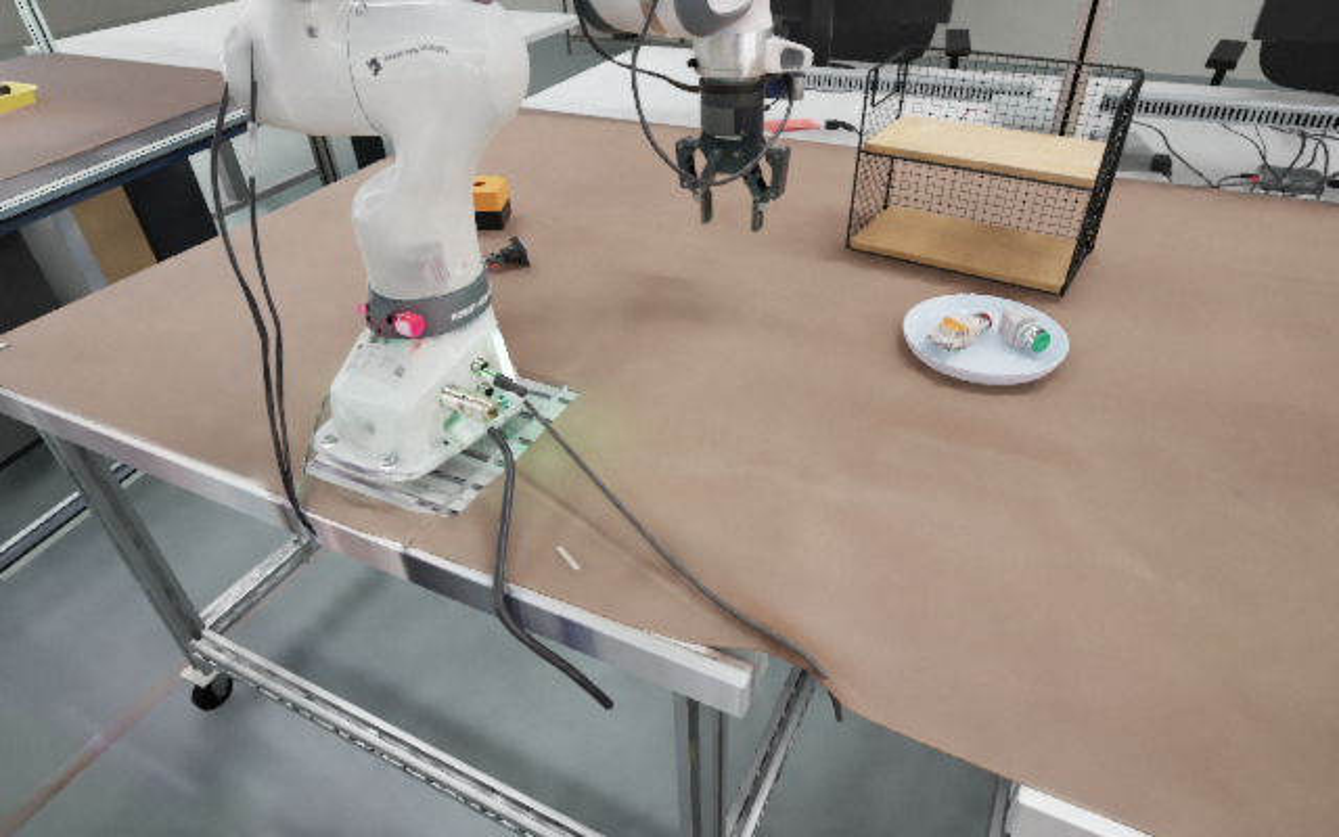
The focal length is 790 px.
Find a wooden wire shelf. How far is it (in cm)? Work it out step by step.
Pixel: (1032, 153)
Endpoints: (857, 151), (1112, 183)
Size in the image = √((1112 - 857)² + (183 - 151)²) = 257 px
Real size ≈ 34.0 cm
Distance from the camera = focal length · real size / size in the image = 790 · 34.0 / 257 = 104.5 cm
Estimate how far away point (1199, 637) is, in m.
0.612
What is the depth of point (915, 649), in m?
0.612
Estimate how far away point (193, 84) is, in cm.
212.1
